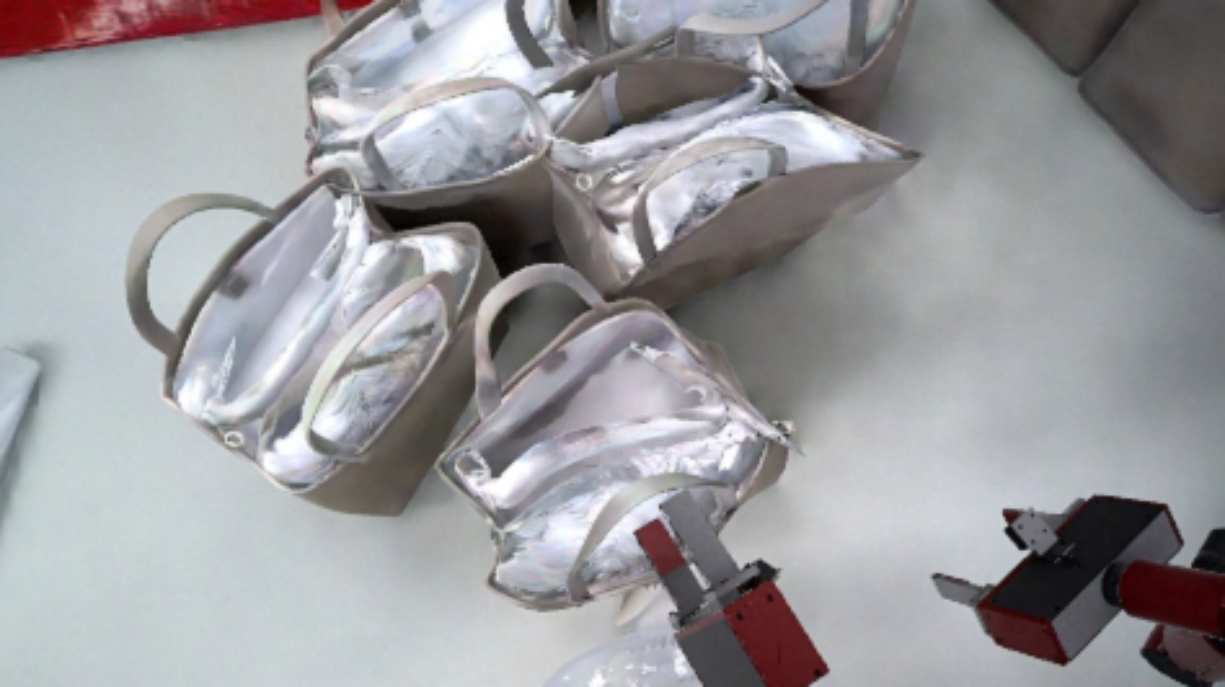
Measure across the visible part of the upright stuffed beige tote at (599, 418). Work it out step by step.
Physical size ≈ 24.7 cm
Opposite edges: (488, 525), (690, 333)
Size in the image = √((690 − 488)² + (525 − 333)²) = 279 px
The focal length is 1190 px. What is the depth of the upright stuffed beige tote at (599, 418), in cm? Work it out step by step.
Distance = focal length × physical size / size in the image = 1190 × 24.7 / 279 = 105.4 cm
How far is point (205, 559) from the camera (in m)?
1.380
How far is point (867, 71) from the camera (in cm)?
105.4
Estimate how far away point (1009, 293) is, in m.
1.323
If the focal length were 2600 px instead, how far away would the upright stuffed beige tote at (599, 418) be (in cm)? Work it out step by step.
Distance = focal length × physical size / size in the image = 2600 × 24.7 / 279 = 230.2 cm
